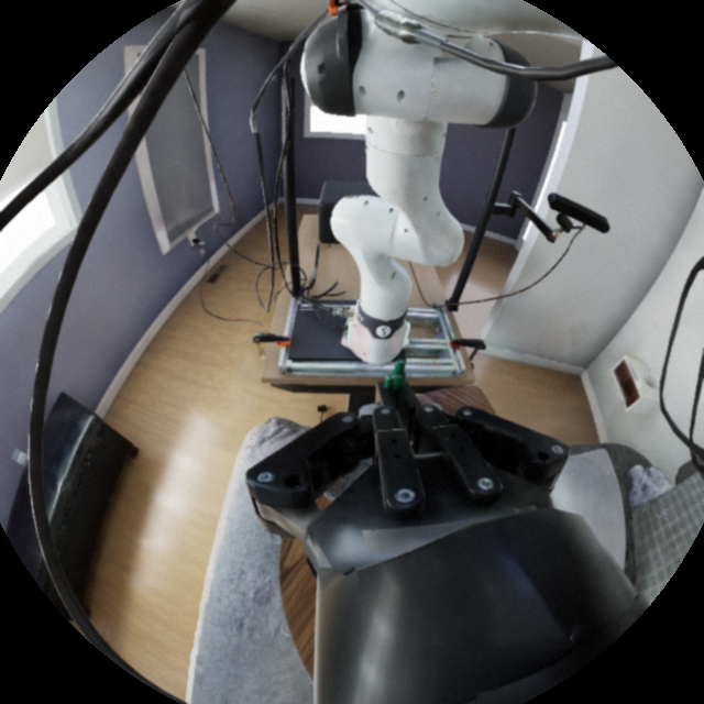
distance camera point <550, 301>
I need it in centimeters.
135.5 cm.
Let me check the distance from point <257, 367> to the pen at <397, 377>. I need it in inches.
approx 61.8 in
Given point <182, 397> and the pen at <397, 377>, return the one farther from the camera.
That's point <182, 397>.
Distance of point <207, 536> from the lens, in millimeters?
Its depth is about 941 mm.
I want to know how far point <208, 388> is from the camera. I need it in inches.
The camera is 57.7 in from point <208, 388>.
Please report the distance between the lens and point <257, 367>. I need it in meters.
Point <257, 367> sits about 1.595 m away.
